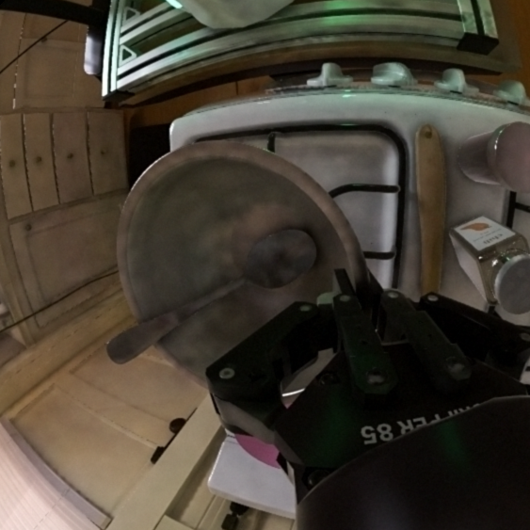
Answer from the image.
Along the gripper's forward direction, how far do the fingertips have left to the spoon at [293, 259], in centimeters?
6.3 cm.
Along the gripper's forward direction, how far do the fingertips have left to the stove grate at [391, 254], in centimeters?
6.3 cm.
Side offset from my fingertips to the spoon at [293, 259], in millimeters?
Left by 34 mm.
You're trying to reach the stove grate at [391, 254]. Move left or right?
Right.
